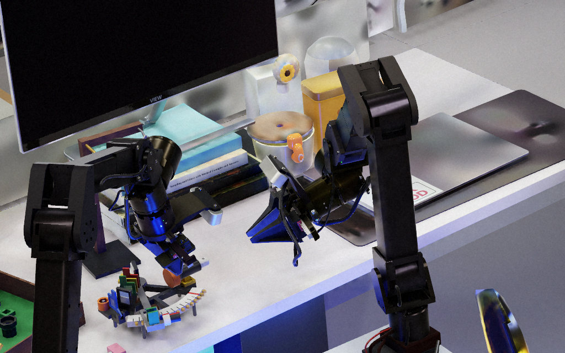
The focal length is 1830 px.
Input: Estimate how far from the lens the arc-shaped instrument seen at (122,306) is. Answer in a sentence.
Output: It's 9.5 ft away.
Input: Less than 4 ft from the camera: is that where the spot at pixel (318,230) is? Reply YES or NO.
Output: NO
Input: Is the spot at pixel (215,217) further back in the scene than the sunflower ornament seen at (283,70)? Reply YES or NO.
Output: NO
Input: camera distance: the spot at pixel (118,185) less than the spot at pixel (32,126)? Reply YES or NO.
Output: YES
